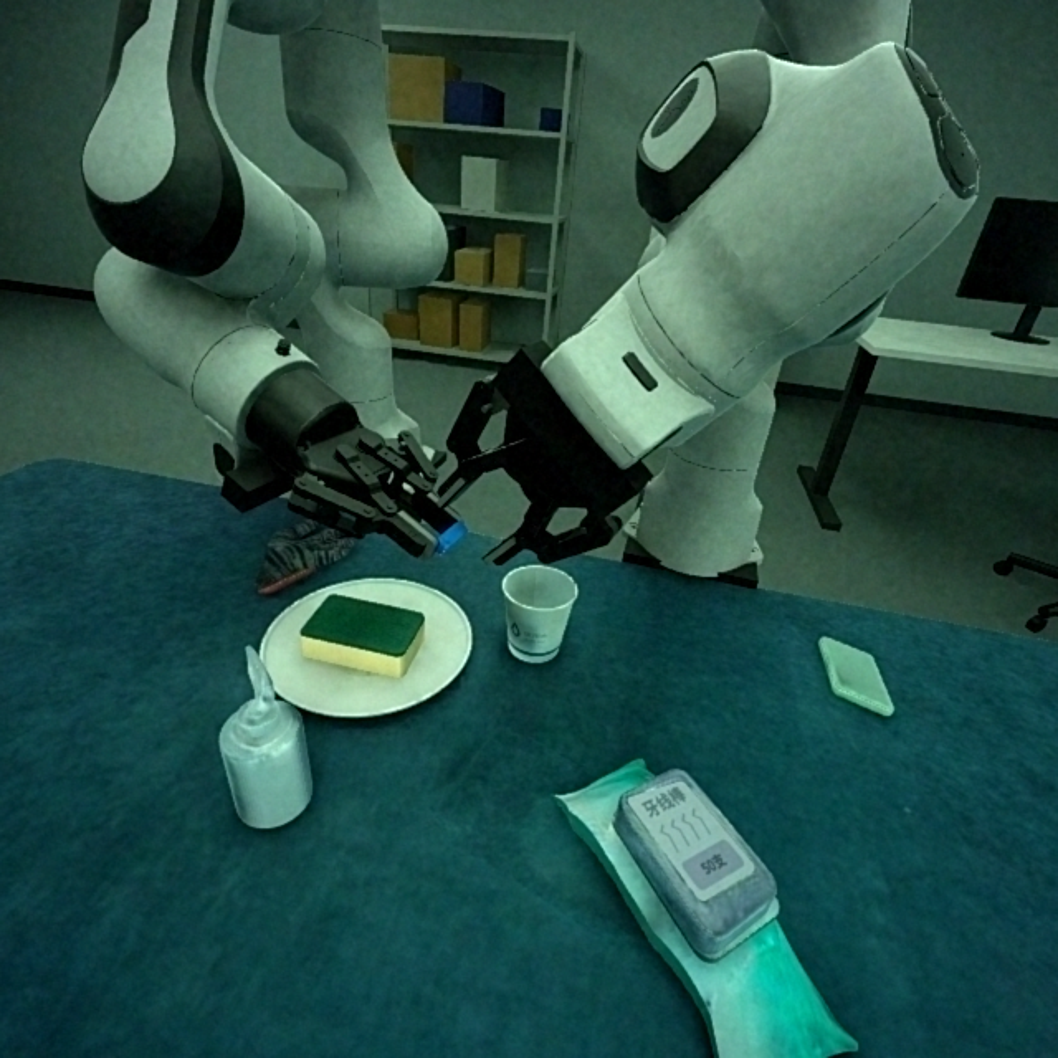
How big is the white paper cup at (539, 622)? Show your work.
Physical size ≈ 9.9 cm
Endpoints: (539, 565), (539, 662)
Size in the image = 662 - 565 = 97 px
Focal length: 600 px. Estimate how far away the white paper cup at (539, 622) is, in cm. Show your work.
Depth = focal length · physical size / size in the image = 600 · 9.9 / 97 = 61.2 cm
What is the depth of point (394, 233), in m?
0.71
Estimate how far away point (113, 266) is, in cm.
46.4
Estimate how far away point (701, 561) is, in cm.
75.5
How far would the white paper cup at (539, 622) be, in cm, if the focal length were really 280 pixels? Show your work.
Depth = focal length · physical size / size in the image = 280 · 9.9 / 97 = 28.6 cm
